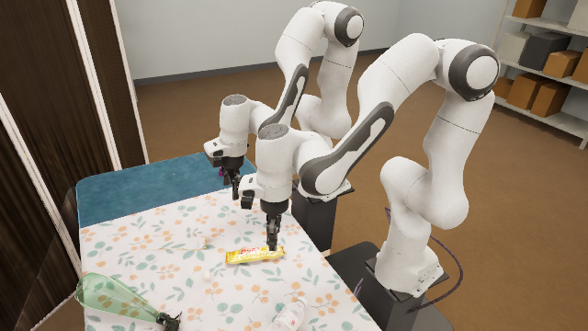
does the camera sit more than 3 m from the yellow snack packet at (264, 250)
(Y/N)
Answer:
N
Could you estimate how far the translucent bottle at (290, 316) is from the camera, in metres? A rough figure will do. Leave out the unit.
Answer:
0.93
Less than 1.3 m between the lens and the green spray bottle at (88, 290)? (Y/N)
Answer:
Y
I want to know how far the yellow snack packet at (264, 250) is from the green spray bottle at (88, 290). Answer in metres. A rough figure will do. Leave out the unit.
Answer:
0.50
